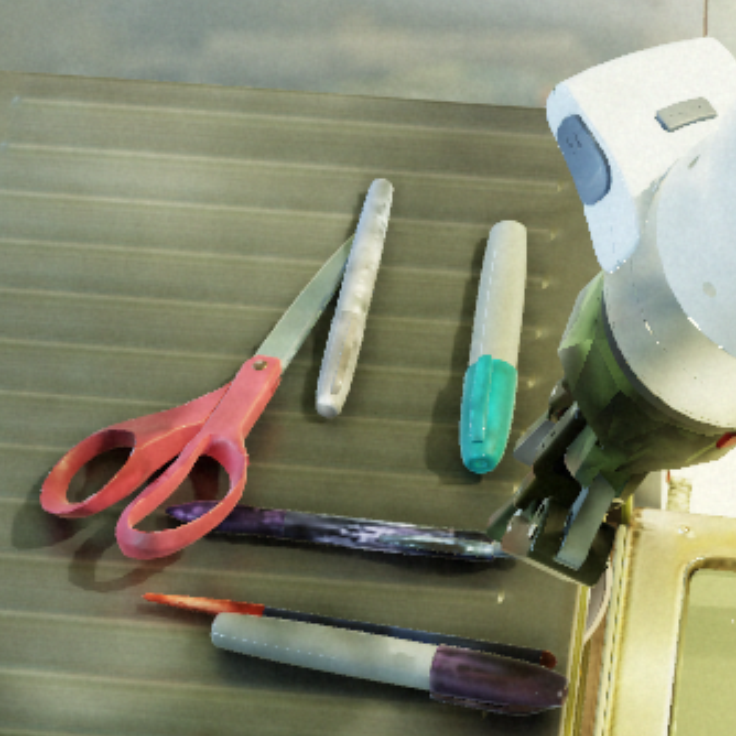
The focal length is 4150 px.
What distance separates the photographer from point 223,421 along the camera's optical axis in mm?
1647

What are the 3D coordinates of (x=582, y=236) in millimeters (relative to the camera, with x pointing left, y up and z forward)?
(-90, 55, 1736)

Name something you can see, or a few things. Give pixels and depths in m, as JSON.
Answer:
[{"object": "dark pen", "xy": [344, 529], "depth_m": 1.615}, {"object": "purple-capped marker", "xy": [375, 648], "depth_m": 1.561}, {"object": "green-capped marker", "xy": [507, 265], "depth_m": 1.705}, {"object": "red-handled scissors", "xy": [221, 410], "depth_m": 1.653}, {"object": "mottled grey marker", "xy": [358, 280], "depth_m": 1.706}]

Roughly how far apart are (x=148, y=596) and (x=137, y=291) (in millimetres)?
171

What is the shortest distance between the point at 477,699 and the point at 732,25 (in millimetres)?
418

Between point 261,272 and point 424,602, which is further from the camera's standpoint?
point 261,272

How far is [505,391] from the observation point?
165.2 cm

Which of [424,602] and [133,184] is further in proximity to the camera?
[133,184]

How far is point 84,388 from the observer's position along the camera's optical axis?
1686 mm

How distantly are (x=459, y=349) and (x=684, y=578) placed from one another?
208mm

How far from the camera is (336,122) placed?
178.8 cm

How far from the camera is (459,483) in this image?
1.642 m

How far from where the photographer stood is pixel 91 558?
1622mm

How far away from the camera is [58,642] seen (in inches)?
62.80

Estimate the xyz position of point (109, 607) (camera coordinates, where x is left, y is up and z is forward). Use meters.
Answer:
(0.100, -0.092, 1.606)

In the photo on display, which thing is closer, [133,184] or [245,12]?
[133,184]

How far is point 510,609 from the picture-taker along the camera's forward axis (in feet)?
5.243

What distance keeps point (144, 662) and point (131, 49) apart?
1.423 feet
